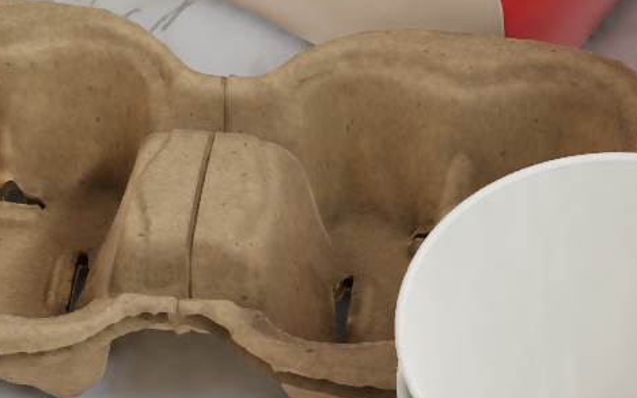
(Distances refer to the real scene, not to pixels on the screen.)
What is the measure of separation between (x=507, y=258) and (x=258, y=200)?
0.106 meters

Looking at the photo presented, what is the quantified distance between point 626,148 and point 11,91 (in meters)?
0.147

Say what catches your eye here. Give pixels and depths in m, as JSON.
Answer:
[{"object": "cardboard cup carrier", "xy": [188, 230], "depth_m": 0.923}]

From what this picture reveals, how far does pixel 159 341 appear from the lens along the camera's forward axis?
0.964 m

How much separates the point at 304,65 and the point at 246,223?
50 millimetres

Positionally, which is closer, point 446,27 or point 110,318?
point 110,318

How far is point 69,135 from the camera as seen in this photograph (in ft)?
3.205

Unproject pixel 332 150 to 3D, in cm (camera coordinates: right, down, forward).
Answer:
(0.3, -1.2, 96.7)

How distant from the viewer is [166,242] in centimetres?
92.2

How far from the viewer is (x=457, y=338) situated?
83.7cm

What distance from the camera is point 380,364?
35.19 inches

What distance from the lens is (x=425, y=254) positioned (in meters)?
0.812

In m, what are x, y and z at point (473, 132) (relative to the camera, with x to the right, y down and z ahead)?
(0.036, -0.016, 0.956)

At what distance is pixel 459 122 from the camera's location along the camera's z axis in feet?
3.133

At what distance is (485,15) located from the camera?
3.200 feet

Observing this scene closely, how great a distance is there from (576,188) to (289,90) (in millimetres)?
139
